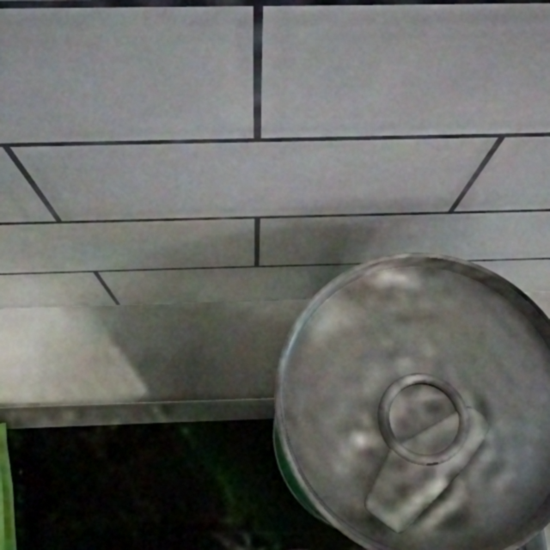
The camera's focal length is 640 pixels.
[INFO] depth of the spot at (20, 363): 0.221 m.
[INFO] the spot at (288, 422) depth (from camera): 0.139 m.
[INFO] camera range to the spot at (491, 382): 0.143 m.
[INFO] the spot at (22, 253) depth (from camera): 0.179 m.
